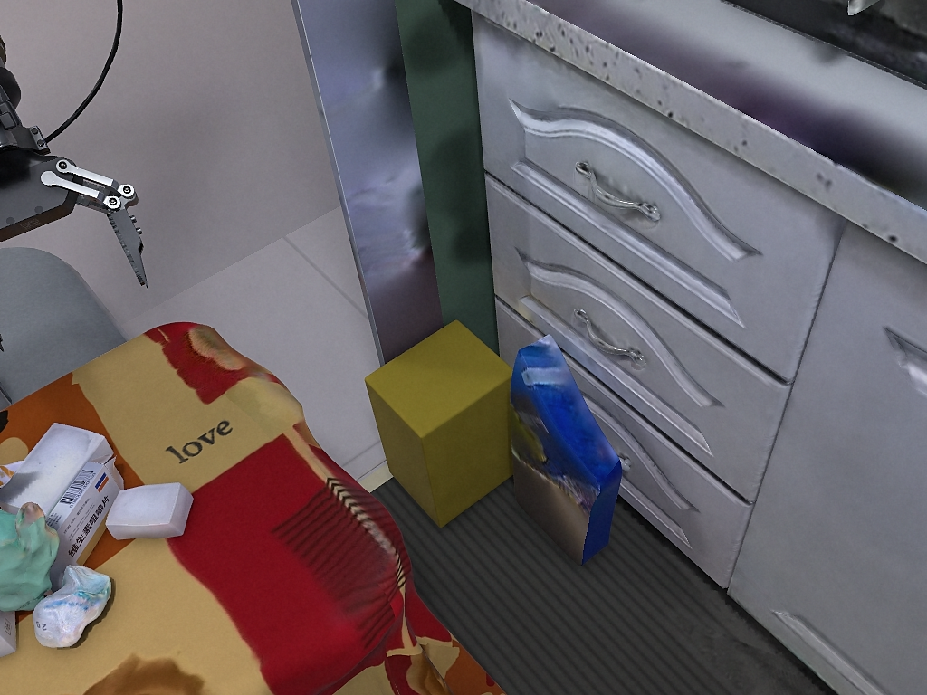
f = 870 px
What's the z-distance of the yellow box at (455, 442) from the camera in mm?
roughly 1221 millimetres
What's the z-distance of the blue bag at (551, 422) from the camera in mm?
roughly 1094 millimetres
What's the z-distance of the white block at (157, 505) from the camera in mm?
roughly 762 millimetres
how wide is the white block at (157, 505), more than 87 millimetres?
no
